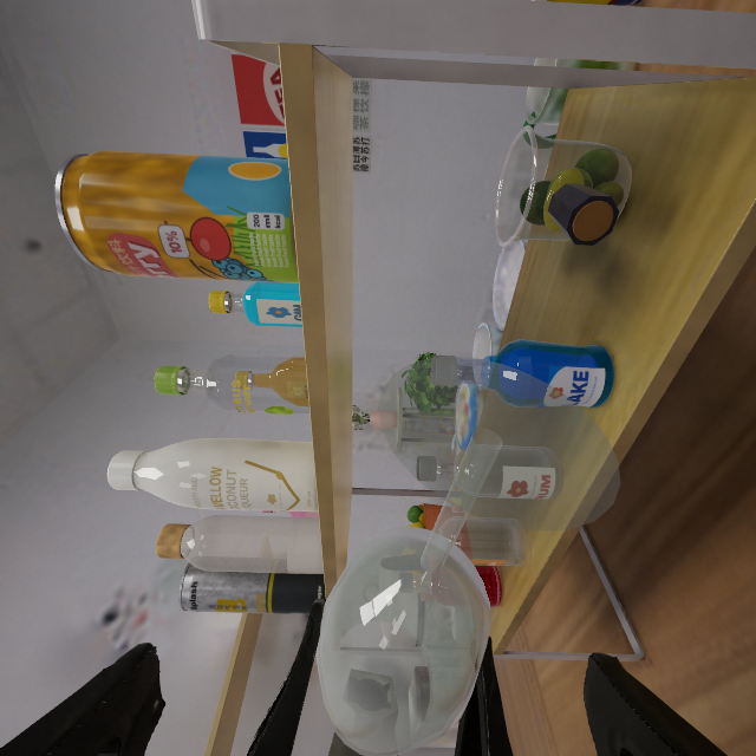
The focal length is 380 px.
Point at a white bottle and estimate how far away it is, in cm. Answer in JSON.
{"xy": [273, 468], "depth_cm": 27.6}
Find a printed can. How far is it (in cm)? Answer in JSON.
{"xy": [246, 241], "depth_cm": 16.7}
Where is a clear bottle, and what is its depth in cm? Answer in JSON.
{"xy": [279, 540], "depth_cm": 33.6}
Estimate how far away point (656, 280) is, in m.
0.191
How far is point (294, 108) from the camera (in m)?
0.127
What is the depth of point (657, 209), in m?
0.192
